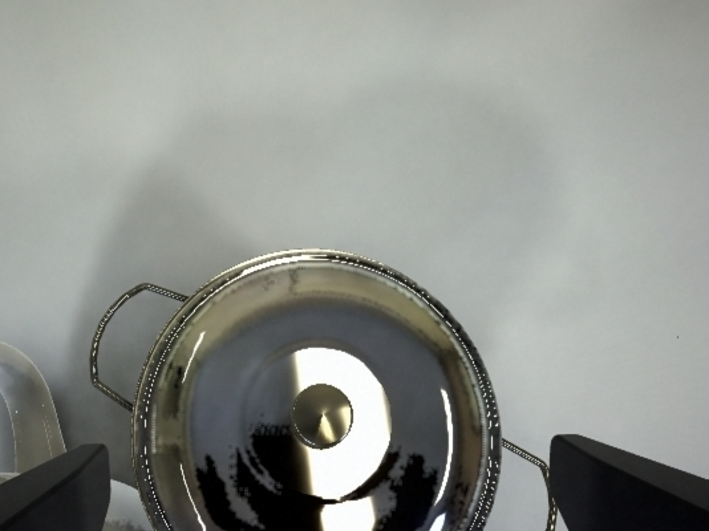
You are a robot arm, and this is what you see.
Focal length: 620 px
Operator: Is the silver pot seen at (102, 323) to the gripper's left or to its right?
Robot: Easy: left.
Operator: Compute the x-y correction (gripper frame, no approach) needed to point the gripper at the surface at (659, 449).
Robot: It's 13.0 centimetres right and 5.3 centimetres down in the gripper's frame.
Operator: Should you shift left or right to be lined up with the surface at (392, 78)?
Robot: Should be right.
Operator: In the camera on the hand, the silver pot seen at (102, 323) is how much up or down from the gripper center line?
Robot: Nudge it 0.5 centimetres up.
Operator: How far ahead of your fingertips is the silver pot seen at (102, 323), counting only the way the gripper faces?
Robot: Around 7.3 centimetres to go.
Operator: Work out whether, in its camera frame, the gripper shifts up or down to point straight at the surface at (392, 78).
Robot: Needs to go up.
